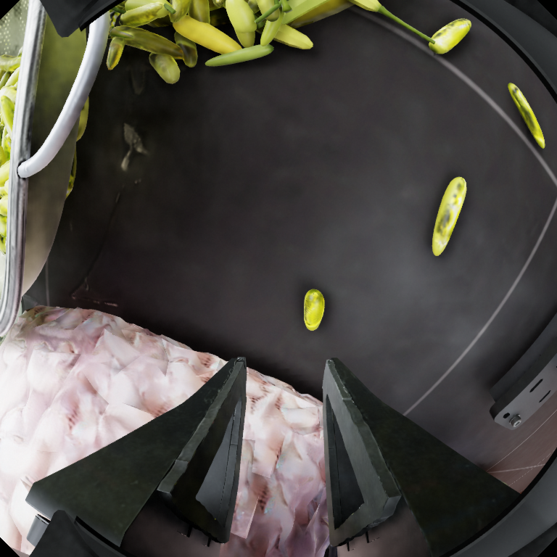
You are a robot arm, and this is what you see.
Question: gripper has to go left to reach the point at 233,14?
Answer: Yes

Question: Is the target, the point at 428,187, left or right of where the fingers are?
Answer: right

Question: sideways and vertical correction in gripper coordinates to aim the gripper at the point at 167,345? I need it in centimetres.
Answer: left by 6.9 and down by 2.4

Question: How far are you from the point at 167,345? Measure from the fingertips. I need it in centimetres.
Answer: 8.2

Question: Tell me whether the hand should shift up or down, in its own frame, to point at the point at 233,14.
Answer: up

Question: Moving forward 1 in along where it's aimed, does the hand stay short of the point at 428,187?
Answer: Yes

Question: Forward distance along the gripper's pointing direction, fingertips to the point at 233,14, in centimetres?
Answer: 4.5

